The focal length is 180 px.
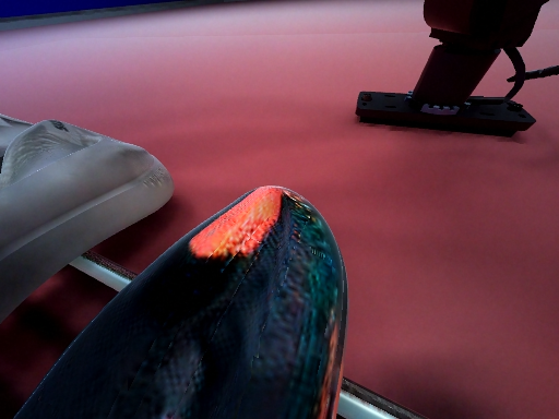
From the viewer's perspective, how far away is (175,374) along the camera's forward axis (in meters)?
0.053

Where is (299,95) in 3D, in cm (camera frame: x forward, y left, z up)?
(34.5, -4.0, 22.3)

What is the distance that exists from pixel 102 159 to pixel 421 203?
0.243 m

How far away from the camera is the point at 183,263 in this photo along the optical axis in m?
0.063

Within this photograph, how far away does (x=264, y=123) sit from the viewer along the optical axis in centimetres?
27.9

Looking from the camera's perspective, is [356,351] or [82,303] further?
[82,303]

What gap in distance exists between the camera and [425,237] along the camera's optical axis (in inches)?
5.59

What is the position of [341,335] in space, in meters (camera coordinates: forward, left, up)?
(0.062, -0.022, -0.045)

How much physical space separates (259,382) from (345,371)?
0.079 m

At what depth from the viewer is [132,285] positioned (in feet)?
0.219

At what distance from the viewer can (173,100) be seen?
1.190ft

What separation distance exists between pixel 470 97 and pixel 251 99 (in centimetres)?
32.8

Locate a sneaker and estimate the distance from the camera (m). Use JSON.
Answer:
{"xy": [74, 208], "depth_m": 0.091}

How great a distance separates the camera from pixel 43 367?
4.06 inches

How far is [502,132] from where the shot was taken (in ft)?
0.722

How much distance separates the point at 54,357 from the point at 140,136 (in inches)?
10.78

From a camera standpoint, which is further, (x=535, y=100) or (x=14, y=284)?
(x=535, y=100)

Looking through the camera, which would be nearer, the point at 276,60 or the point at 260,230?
the point at 260,230
